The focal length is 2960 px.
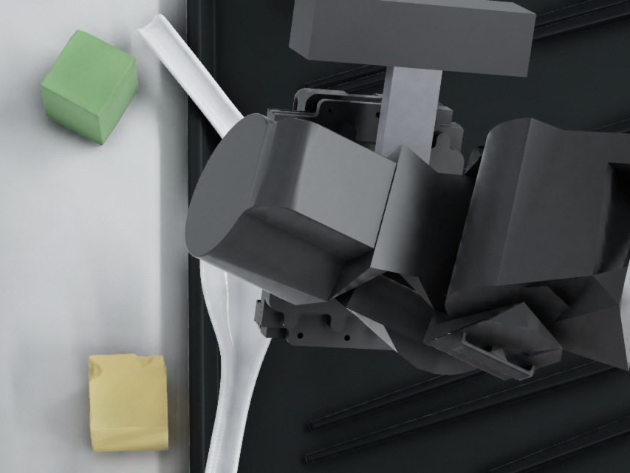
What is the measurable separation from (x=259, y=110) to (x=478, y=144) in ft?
0.337

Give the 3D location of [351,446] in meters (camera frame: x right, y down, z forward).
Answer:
(0.016, 0.092, 1.309)

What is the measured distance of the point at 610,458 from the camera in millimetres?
1316

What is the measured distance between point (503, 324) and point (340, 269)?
0.074 m

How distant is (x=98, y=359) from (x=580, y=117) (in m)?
0.260

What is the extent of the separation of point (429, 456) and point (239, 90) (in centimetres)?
19.8

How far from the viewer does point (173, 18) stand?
4.583ft

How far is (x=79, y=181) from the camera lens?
4.468 feet

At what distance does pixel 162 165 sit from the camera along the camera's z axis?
1367mm

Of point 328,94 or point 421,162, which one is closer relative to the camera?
point 421,162

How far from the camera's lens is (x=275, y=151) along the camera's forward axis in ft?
3.433

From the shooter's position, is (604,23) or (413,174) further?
(604,23)

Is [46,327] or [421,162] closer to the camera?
[421,162]

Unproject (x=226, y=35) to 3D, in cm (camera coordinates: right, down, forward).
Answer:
(-4.2, -9.4, 139.0)

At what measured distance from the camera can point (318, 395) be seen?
4.338 ft

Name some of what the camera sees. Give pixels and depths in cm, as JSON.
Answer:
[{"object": "white spoon", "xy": [176, 52], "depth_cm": 136.6}, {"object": "green cube", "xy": [91, 93], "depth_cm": 134.3}, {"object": "yellow cube", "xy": [143, 417], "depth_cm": 128.3}]

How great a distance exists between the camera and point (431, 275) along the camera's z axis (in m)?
1.056

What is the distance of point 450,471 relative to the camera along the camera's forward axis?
1.311 meters
